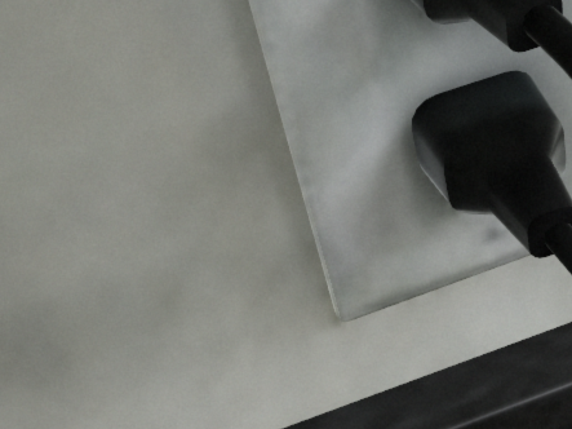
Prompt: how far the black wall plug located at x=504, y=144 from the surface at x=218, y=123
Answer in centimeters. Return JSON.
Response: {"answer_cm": 5.6}

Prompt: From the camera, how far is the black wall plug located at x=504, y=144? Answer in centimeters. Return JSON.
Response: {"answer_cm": 19.9}

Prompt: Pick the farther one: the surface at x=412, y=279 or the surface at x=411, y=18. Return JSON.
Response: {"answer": "surface at x=412, y=279"}

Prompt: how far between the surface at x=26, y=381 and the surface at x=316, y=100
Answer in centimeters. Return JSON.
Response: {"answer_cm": 9.1}

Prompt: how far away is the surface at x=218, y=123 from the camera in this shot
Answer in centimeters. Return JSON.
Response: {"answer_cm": 20.9}

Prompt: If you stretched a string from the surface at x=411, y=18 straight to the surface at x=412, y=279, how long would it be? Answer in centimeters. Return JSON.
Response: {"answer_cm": 6.5}

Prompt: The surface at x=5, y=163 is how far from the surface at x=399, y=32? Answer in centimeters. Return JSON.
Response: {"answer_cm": 7.9}

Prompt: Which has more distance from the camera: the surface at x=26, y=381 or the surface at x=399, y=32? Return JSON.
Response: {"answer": "surface at x=26, y=381"}

